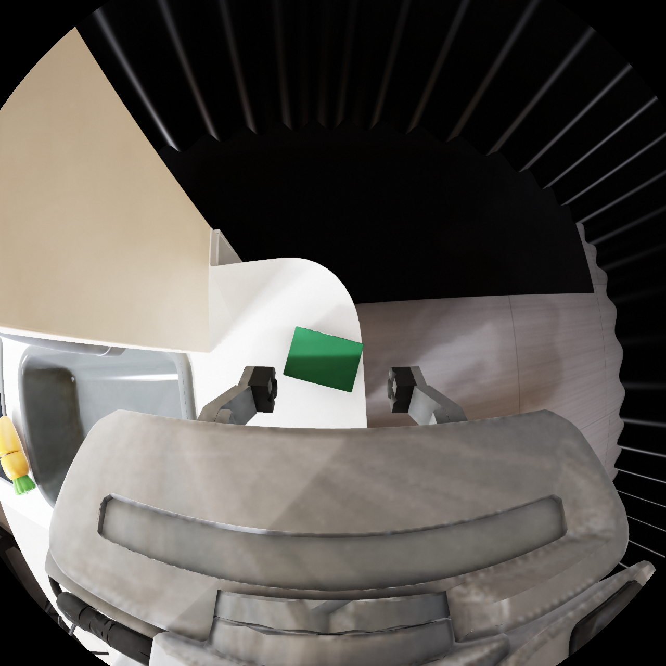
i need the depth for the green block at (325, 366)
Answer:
14.0 centimetres.
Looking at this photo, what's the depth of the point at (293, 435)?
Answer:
8.6 centimetres.
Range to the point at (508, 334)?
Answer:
77.2 centimetres.
